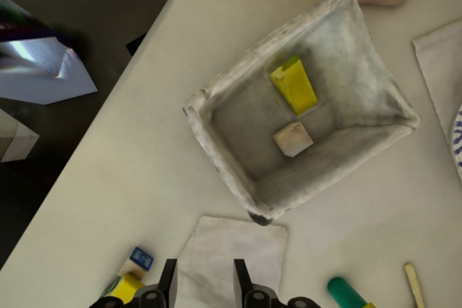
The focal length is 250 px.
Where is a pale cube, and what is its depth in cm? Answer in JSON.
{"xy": [298, 138], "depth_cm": 28.3}
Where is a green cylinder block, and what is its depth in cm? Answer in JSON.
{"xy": [340, 294], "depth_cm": 30.6}
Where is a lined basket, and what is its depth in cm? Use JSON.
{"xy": [357, 132], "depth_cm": 27.0}
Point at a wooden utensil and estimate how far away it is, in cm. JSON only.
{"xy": [412, 276], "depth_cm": 33.0}
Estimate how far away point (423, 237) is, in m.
0.329
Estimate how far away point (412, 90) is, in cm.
31.5
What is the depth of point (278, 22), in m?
0.309
